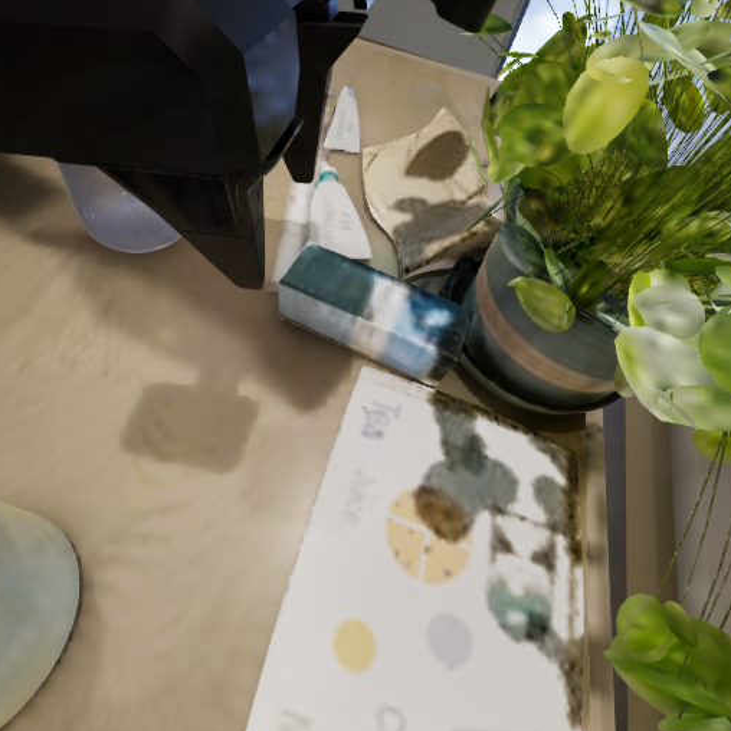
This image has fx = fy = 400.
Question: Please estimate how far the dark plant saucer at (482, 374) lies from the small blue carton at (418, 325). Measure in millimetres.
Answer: about 58 millimeters

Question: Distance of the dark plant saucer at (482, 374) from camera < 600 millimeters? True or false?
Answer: true

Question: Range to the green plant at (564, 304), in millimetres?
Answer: about 179 millimeters

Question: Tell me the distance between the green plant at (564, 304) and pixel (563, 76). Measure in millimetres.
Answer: about 104 millimeters

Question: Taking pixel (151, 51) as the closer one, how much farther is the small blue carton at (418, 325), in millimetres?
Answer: about 194 millimeters

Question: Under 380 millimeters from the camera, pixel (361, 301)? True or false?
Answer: true

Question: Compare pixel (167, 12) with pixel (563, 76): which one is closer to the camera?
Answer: pixel (167, 12)

